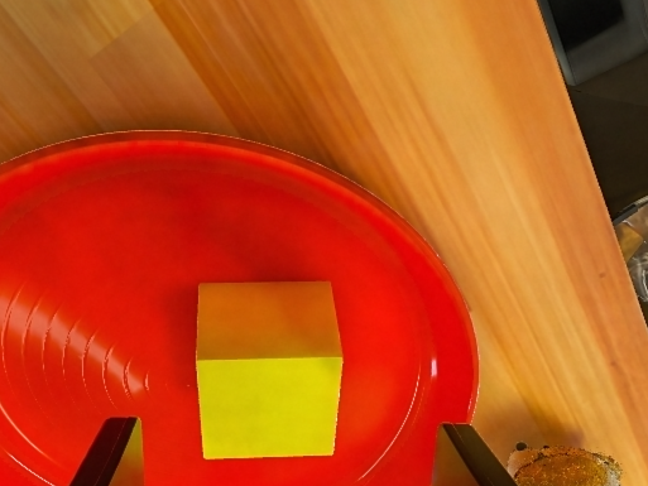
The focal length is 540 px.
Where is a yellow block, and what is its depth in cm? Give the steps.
Pixel: (289, 407)
Edges: (268, 282), (271, 456)
Size in pixels = √((271 - 268)² + (456 - 282)²) = 174 px
Physical size ≈ 5.3 cm
Depth = focal length · physical size / size in pixels = 540 · 5.3 / 174 = 16.4 cm
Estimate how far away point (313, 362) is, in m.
0.149
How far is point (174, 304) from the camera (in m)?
0.169
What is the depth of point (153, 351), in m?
0.179
